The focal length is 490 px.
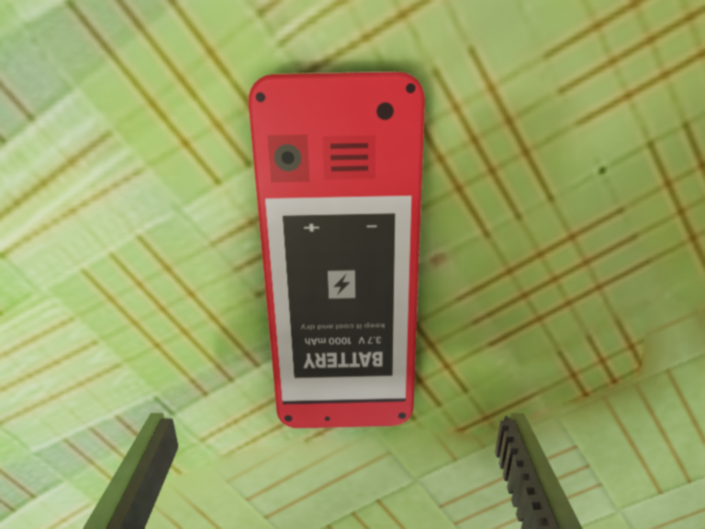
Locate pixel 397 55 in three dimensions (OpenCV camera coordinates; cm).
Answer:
(1.2, -5.7, 13.3)

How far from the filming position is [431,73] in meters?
0.135

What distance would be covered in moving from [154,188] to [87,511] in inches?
5.42

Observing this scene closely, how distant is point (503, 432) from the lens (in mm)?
135

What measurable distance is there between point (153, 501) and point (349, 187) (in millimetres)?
96

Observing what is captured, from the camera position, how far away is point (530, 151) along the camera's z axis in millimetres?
144

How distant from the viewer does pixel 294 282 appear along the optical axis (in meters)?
0.144

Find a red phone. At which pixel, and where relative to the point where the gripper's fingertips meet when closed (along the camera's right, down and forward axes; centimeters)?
(339, 187), offset (0.1, -6.9, -0.6)

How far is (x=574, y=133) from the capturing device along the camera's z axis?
0.466 feet

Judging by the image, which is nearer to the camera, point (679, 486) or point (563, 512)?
point (563, 512)

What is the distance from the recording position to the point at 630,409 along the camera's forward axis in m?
0.179

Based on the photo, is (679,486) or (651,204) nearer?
(651,204)

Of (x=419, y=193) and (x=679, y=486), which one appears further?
(x=679, y=486)

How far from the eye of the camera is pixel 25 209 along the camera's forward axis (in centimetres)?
14.8

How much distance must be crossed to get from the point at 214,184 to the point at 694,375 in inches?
7.00

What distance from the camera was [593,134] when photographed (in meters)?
0.142

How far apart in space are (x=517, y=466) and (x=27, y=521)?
19.3 centimetres

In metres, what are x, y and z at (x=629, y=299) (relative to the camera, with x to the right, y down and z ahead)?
(0.092, 0.012, 0.162)
